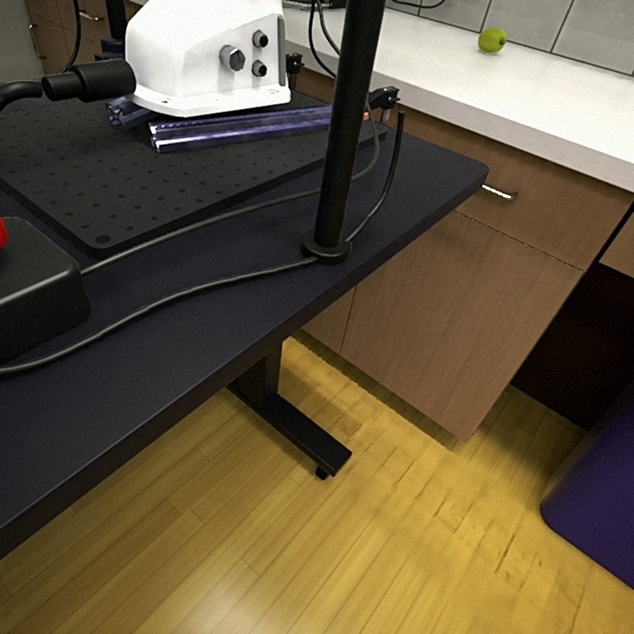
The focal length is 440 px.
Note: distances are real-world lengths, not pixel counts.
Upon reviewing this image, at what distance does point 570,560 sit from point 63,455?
1236mm

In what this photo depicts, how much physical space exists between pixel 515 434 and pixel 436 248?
0.71 m

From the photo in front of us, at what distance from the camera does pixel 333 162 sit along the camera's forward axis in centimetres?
34.3

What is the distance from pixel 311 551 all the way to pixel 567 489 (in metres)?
0.62

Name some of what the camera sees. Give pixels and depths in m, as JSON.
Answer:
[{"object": "cabinet door", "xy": [479, 276], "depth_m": 0.911}, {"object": "green fruit", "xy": [493, 44], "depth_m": 1.010}]

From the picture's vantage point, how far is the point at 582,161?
2.191ft

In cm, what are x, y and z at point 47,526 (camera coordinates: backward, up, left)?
(-98.1, -46.8, 60.2)

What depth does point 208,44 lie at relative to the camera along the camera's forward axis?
1.507ft

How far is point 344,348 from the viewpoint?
131.5cm

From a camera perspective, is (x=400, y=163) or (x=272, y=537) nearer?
(x=400, y=163)

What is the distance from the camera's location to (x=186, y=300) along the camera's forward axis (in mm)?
342

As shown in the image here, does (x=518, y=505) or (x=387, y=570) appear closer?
(x=387, y=570)

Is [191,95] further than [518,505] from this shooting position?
No

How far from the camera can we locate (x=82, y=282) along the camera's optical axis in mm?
299

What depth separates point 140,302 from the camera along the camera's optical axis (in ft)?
1.10

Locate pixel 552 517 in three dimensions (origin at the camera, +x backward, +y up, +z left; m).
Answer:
(-1.094, -0.499, -0.587)

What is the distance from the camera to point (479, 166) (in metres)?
0.61

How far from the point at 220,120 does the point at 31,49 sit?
5.426 ft
